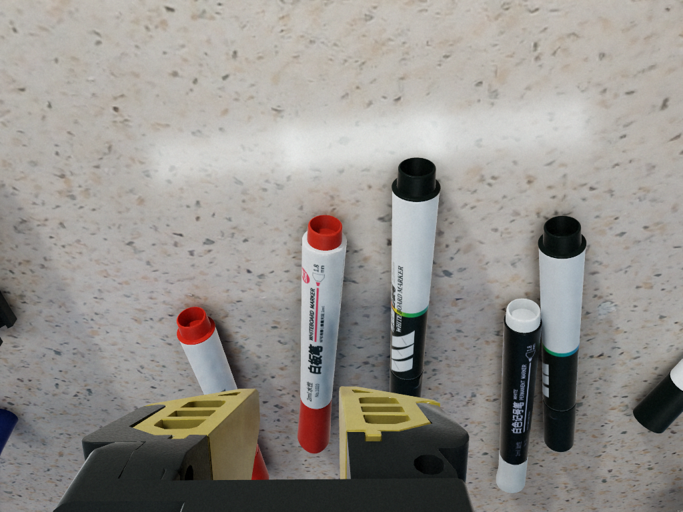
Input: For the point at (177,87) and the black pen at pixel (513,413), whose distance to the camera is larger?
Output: The black pen at pixel (513,413).
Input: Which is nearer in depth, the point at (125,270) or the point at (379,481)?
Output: The point at (379,481).
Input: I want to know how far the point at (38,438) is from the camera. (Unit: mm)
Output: 328 mm.
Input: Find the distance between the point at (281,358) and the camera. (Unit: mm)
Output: 274 mm.
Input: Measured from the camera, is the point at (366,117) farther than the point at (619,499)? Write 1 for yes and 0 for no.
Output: 0
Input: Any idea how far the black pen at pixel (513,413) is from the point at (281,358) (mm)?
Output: 114 mm.
